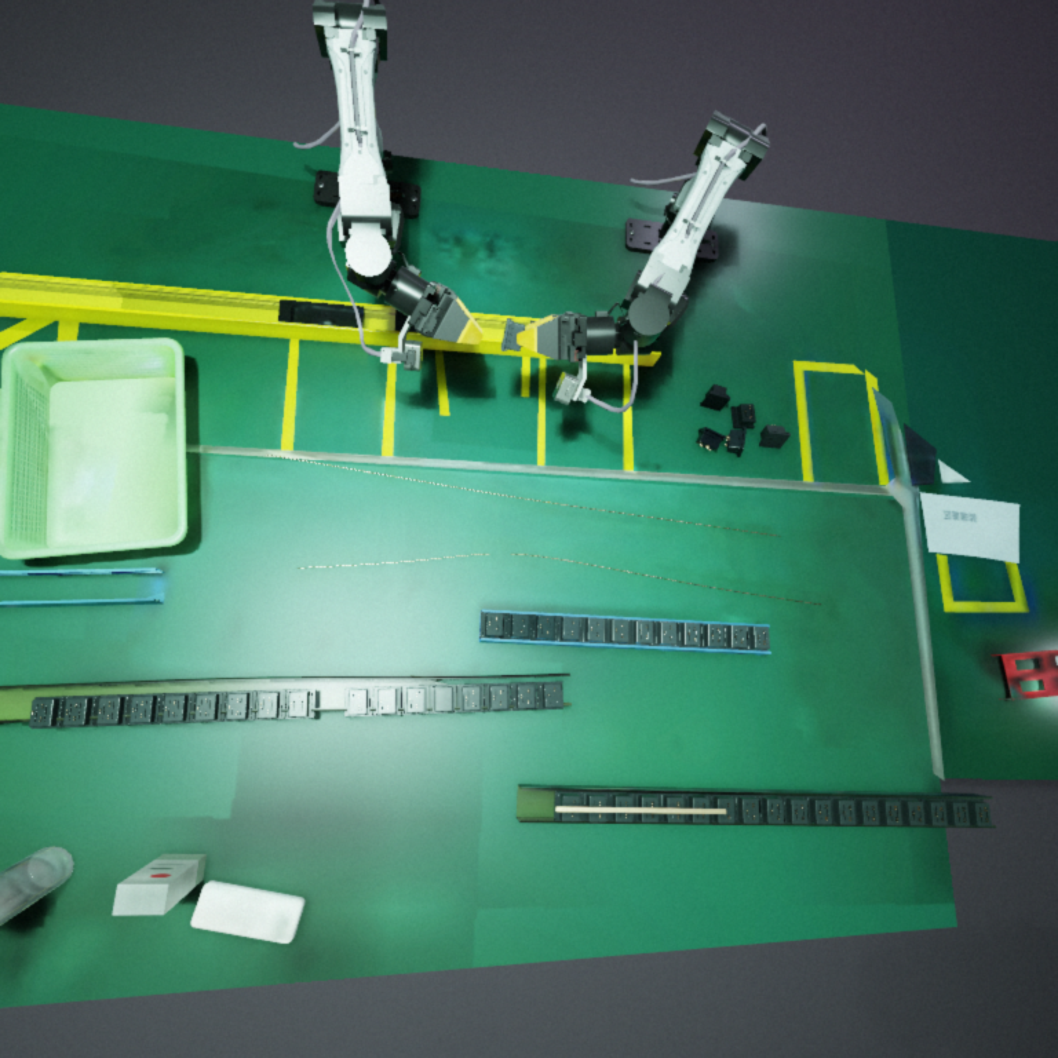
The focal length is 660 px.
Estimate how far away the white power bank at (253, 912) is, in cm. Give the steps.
Physical span: about 14.7 cm
Edges: (197, 902), (298, 921)
Span in pixels = sqrt((298 - 197)^2 + (921 - 902)^2) = 103 px
Depth = focal length * physical span / span in pixels = 660 * 14.7 / 103 = 94.2 cm
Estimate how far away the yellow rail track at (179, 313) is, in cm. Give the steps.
Physical span: about 7.2 cm
Edges: (178, 330), (182, 288)
Span in pixels = sqrt((182 - 178)^2 + (330 - 288)^2) = 42 px
Depth = focal length * physical span / span in pixels = 660 * 7.2 / 42 = 113.1 cm
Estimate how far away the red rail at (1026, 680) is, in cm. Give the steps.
Physical span: about 8.5 cm
Edges: (1024, 653), (1028, 698)
Span in pixels = sqrt((1028 - 1024)^2 + (698 - 653)^2) = 45 px
Depth = focal length * physical span / span in pixels = 660 * 8.5 / 45 = 124.7 cm
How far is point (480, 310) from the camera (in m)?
1.278
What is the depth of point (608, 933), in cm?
105.8
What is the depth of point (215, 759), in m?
1.023
